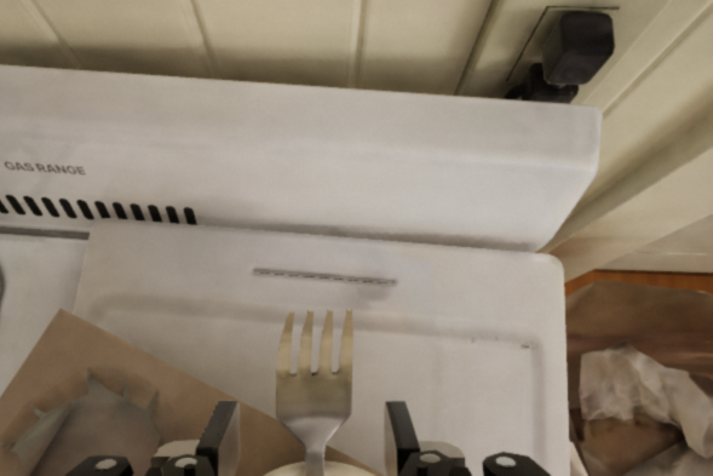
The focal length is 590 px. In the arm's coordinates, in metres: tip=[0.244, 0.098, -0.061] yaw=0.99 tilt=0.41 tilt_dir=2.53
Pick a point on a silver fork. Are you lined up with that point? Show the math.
Silver fork: at (302, 395)
Spot straight below the gripper: (311, 422)
Offset right in the image ≈ -0.003 m
Offset up in the image ≈ 0.010 m
Image right, in the arm's axes = (cos(yaw), sin(yaw)) = (cos(0.99), sin(0.99)) = (0.549, 0.836)
Image up, in the arm's axes = (-sin(yaw), cos(yaw)) = (-0.836, 0.549)
Move = offset right × image right + offset up × image up = -0.003 × (0.549, 0.836) + 0.010 × (-0.836, 0.549) = (-0.010, 0.003) m
Goal = tip + move = (0.244, 0.098) + (-0.010, 0.003) = (0.234, 0.101) m
Distance to move = √((-0.010)² + 0.003²) = 0.010 m
Lined up (within 0.02 m)? 0.010 < 0.02, so yes
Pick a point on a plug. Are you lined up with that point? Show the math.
Plug: at (592, 42)
Spot straight below the gripper: (311, 422)
Offset right in the image ≈ 0.127 m
Offset up in the image ≈ 0.164 m
Image right, in the arm's axes = (cos(yaw), sin(yaw)) = (cos(0.99), sin(0.99)) = (0.549, 0.836)
Image up, in the arm's axes = (-sin(yaw), cos(yaw)) = (-0.836, 0.549)
Move = offset right × image right + offset up × image up = 0.127 × (0.549, 0.836) + 0.164 × (-0.836, 0.549) = (-0.067, 0.196) m
Goal = tip + move = (0.244, 0.098) + (-0.067, 0.196) = (0.177, 0.294) m
Distance to move = √((-0.067)² + 0.196²) = 0.207 m
Lined up (within 0.02 m)? 0.207 ≥ 0.02, so no
